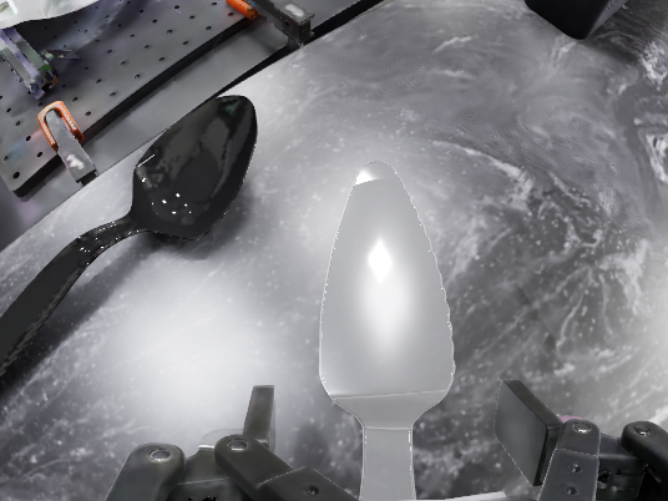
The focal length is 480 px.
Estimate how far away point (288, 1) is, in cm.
34.9
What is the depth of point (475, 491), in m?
0.187
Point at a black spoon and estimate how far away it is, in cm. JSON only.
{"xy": [202, 145], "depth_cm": 23.3}
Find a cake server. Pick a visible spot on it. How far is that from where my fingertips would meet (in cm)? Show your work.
Where the fingertips would meet: at (385, 396), depth: about 16.8 cm
Cake server: at (400, 380), depth: about 19.5 cm
Ahead = object depth - fingertip depth = 19.5 - 16.8 = 2.7 cm
Right of the fingertips: about 1.1 cm
Down from the fingertips: about 0.1 cm
Distance = sqrt(ahead^2 + right^2 + down^2) = sqrt(2.7^2 + 1.1^2 + 0.1^2) = 2.9 cm
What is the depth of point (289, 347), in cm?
21.2
